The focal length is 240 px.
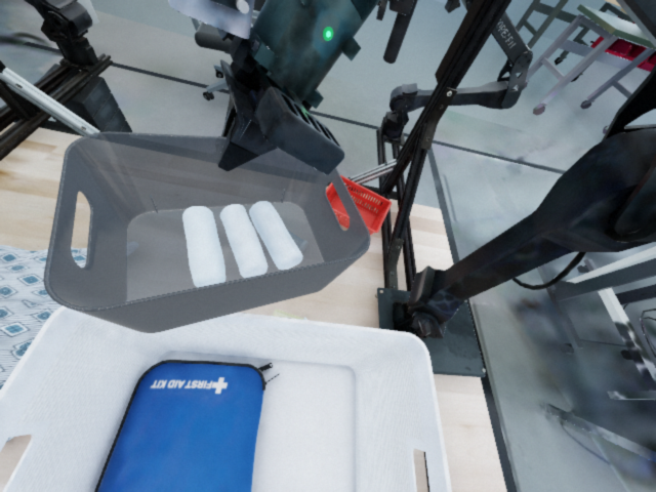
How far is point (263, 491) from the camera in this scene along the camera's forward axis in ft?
1.11

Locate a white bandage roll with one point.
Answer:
(287, 256)

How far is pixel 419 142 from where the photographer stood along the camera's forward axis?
1.619ft

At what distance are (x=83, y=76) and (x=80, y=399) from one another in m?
0.84

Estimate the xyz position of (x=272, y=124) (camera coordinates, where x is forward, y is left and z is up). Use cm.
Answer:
(13.0, 3.0, 6.5)

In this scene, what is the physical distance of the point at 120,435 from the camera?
0.30 metres

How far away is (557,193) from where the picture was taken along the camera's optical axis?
21.9 cm

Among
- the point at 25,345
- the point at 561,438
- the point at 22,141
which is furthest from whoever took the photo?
the point at 561,438

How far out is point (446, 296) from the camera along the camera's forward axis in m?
0.34

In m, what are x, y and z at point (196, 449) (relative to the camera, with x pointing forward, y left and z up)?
(0.301, 0.163, -0.252)

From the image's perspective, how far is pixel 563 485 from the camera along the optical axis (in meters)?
1.16

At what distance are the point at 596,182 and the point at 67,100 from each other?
102.4 centimetres

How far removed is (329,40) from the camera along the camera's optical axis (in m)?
0.16

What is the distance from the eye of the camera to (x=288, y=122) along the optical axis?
0.418ft

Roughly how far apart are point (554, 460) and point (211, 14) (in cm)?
198.6

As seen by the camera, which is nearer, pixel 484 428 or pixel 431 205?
pixel 484 428

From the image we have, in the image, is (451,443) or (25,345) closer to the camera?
(25,345)

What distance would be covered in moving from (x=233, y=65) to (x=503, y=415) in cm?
177.4
